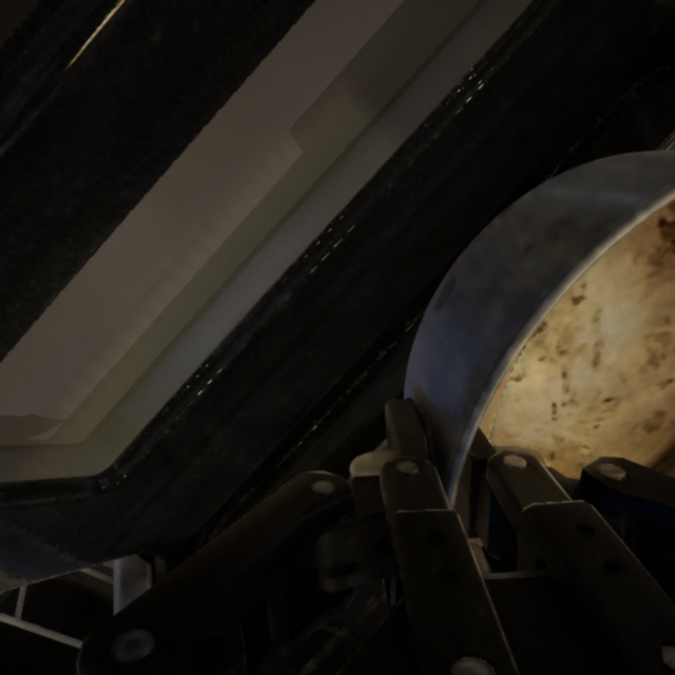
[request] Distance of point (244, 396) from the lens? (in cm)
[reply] 40.1
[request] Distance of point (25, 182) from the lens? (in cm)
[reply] 17.9
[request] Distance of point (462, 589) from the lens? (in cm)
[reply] 8.5
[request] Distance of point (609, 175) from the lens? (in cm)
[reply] 14.9
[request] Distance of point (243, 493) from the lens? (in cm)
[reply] 58.7
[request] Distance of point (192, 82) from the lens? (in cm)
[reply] 19.6
